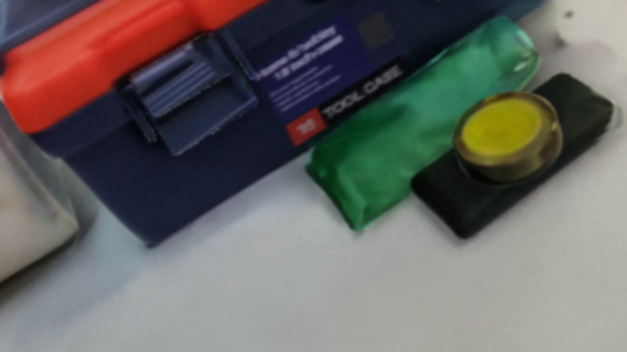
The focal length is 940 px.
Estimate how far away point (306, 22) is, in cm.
65.0
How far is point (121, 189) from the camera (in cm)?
63.3
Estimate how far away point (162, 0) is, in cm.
59.7
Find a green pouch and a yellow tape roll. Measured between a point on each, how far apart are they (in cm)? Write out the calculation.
Green pouch: at (421, 115), depth ~ 67.0 cm
Yellow tape roll: at (503, 142), depth ~ 60.6 cm
Difference across the image ~ 5.3 cm
Depth difference = 67.0 - 60.6 = 6.4 cm
Distance = sqrt(difference across the image**2 + depth difference**2) = sqrt(5.3**2 + 6.4**2) = 8.3 cm
